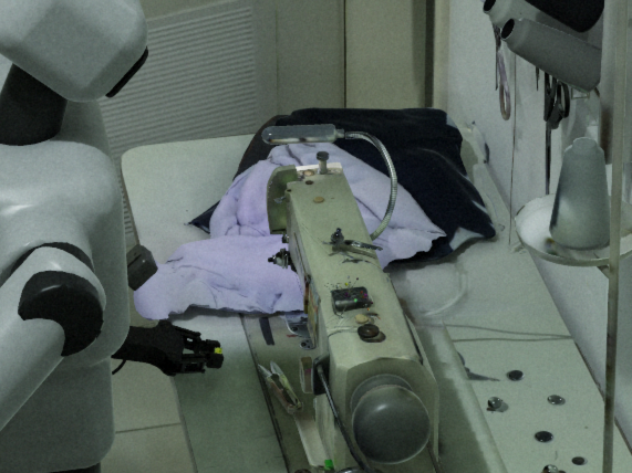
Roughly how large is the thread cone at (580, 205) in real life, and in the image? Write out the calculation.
True span ≈ 12.8 cm
Opposite edges: (578, 250), (585, 137)
Apparent span = √((585 - 578)² + (250 - 137)²) = 113 px
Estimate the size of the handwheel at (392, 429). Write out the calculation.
True span ≈ 10.1 cm
Opposite edges: (367, 378), (408, 460)
Apparent span = √((408 - 367)² + (460 - 378)²) = 92 px
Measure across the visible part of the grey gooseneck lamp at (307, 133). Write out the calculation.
True span ≈ 10.1 cm
Opposite edges: (262, 135), (344, 132)
Apparent span = √((344 - 262)² + (135 - 132)²) = 82 px
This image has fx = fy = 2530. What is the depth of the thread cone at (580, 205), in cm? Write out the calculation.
Depth = focal length × true span / apparent span = 2530 × 12.8 / 113 = 286.6 cm
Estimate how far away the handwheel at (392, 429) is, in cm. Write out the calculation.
Depth = focal length × true span / apparent span = 2530 × 10.1 / 92 = 277.8 cm
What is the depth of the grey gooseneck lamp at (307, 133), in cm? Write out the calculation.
Depth = focal length × true span / apparent span = 2530 × 10.1 / 82 = 311.6 cm
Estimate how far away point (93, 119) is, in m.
2.615
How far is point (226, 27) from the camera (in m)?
4.423
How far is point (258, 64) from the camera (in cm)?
449.2
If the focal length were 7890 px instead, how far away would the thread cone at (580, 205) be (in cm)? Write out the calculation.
Depth = focal length × true span / apparent span = 7890 × 12.8 / 113 = 893.7 cm
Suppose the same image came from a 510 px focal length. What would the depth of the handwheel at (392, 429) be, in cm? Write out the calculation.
Depth = focal length × true span / apparent span = 510 × 10.1 / 92 = 56.0 cm
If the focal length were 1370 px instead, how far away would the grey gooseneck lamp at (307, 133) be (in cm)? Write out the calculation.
Depth = focal length × true span / apparent span = 1370 × 10.1 / 82 = 168.7 cm
